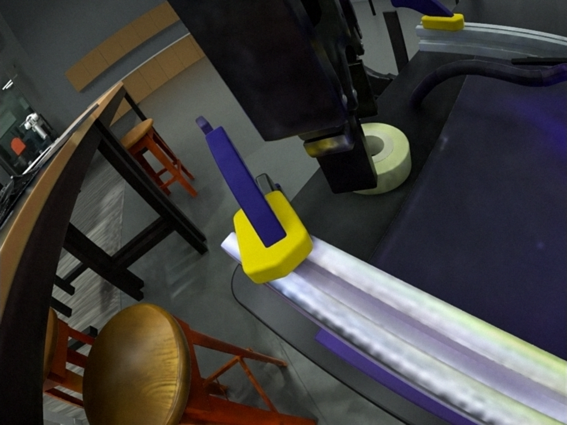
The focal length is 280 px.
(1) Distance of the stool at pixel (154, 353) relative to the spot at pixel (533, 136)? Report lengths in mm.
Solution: 583mm
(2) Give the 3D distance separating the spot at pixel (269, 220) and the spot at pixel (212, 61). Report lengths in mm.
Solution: 57mm
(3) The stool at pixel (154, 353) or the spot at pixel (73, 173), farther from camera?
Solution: the spot at pixel (73, 173)
